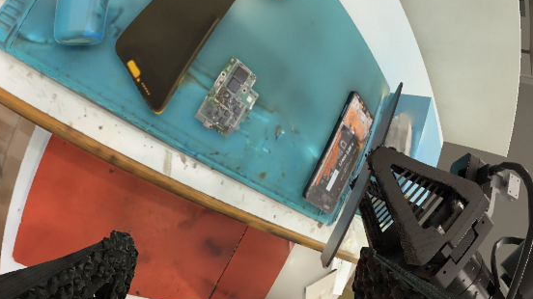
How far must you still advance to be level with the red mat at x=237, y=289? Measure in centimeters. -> 18.0 centimeters
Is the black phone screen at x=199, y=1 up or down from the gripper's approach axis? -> Up
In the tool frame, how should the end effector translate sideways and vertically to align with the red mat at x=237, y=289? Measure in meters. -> 0.027 meters to the left, 0.245 meters down
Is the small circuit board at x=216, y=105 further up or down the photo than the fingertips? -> Up
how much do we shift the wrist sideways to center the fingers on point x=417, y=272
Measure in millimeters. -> 121 millimeters to the right
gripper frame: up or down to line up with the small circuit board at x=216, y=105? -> Up
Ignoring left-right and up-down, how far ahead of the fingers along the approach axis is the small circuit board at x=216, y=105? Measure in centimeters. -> 14.9 centimeters
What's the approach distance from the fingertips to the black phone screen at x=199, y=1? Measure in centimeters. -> 14.8 centimeters
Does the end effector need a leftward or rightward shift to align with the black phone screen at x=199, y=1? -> Left
